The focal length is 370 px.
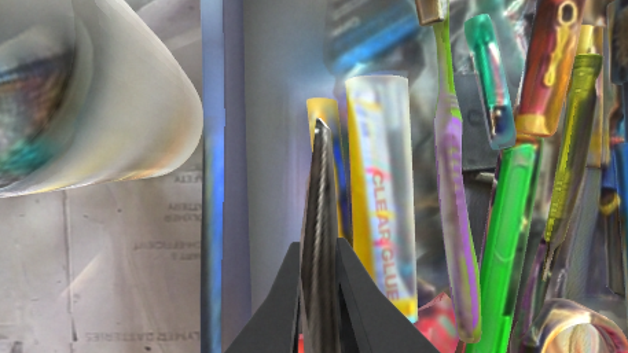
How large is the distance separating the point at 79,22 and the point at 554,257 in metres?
0.24

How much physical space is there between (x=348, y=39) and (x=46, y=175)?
6.37 inches

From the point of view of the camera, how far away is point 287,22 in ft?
0.66

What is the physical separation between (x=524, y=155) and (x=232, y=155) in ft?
0.48

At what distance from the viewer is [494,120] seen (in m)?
0.19

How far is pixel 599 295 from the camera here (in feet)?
0.71

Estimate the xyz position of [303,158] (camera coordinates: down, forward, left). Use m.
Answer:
(-0.010, 0.198, 0.006)

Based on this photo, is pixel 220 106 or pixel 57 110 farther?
pixel 220 106

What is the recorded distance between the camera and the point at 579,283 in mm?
218

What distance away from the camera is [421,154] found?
20.2 centimetres

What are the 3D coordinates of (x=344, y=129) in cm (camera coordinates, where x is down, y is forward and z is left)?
(-2.5, 19.7, -1.6)

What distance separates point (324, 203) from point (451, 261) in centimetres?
10.0

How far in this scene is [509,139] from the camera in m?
0.19

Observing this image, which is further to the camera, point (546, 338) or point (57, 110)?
point (546, 338)

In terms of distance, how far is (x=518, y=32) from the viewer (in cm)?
20.7

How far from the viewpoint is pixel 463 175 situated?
0.694ft

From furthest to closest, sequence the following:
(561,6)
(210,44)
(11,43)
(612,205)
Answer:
(612,205) → (561,6) → (210,44) → (11,43)

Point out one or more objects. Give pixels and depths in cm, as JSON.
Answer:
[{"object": "toothbrush", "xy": [452, 205], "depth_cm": 19.2}, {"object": "olive green screwdriver", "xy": [575, 140], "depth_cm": 19.2}]
